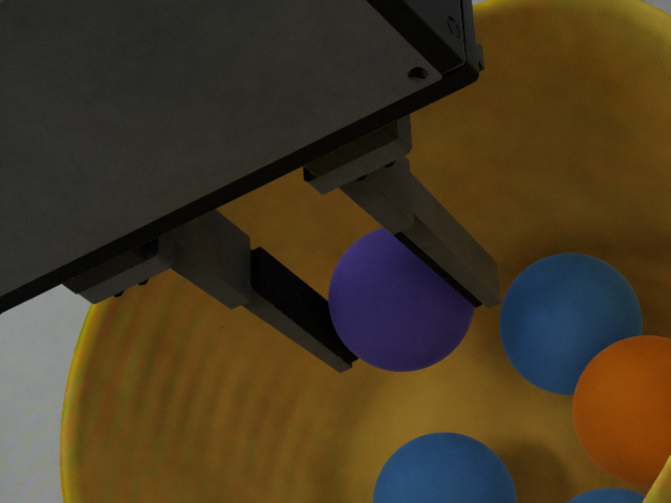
<question>I want the depth gap: how far behind pixel (117,337) is pixel (21,477)?</question>
<answer>~14.7 centimetres.</answer>
<question>Find the distance between pixel (464,132) and the camera.</question>
<answer>~61.3 centimetres.</answer>
<question>What is the depth value of pixel (316,111)?</question>
<answer>~48.9 centimetres.</answer>
